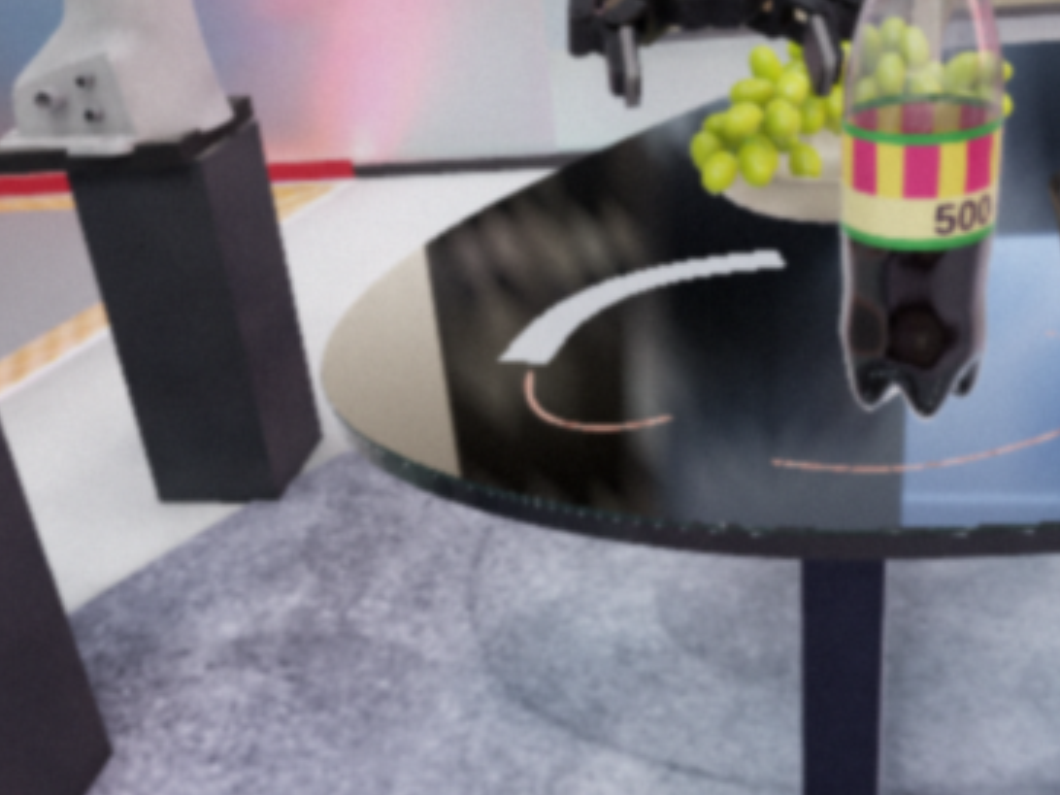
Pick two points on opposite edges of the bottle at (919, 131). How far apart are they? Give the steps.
Physical size ≈ 6.2 cm
Endpoints: (841, 131), (1001, 133)
Apparent size = sqrt((1001 - 841)^2 + (133 - 131)^2) = 160 px
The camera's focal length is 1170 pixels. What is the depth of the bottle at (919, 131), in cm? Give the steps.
Depth = focal length * physical size / apparent size = 1170 * 6.2 / 160 = 45.3 cm
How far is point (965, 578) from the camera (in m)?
1.004
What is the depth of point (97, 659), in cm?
103.1
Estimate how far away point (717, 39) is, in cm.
206.7
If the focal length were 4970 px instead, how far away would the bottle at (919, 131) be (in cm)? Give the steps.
Depth = focal length * physical size / apparent size = 4970 * 6.2 / 160 = 192.6 cm
